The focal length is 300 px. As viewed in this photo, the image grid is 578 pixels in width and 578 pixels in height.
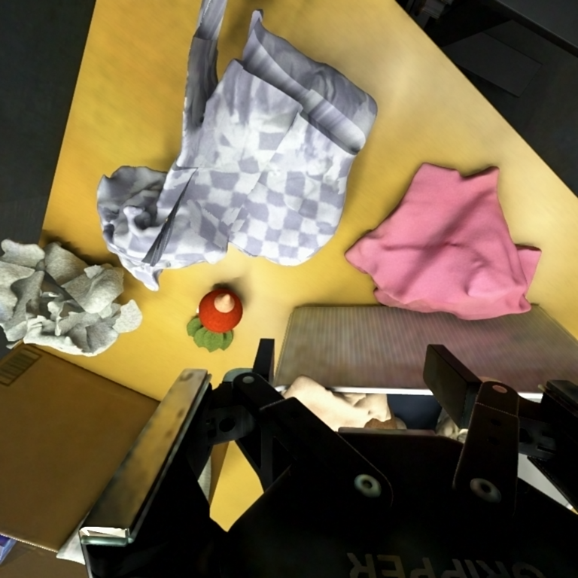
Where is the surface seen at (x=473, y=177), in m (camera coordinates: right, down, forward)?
(0.200, -0.122, 0.330)

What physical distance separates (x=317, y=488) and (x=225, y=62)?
1.236ft

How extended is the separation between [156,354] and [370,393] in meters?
0.420

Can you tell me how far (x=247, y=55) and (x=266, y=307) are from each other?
0.324 m

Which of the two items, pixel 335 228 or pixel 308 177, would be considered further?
pixel 335 228

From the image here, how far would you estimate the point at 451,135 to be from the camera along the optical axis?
0.324m

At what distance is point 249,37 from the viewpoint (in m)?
0.223

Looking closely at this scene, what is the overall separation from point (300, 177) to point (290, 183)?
0.012 m

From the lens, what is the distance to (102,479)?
0.514 metres

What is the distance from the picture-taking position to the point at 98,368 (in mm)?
621

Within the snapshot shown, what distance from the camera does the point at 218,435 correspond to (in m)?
0.108

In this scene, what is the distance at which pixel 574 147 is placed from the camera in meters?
0.926

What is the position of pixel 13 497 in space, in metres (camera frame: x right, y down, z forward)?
(-0.404, 0.306, 0.445)

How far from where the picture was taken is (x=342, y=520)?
2.53 inches

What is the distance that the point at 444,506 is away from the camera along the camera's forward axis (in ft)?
0.222

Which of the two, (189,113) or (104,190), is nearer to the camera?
(189,113)

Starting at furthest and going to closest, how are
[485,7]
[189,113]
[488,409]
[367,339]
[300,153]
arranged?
[485,7] → [367,339] → [300,153] → [189,113] → [488,409]
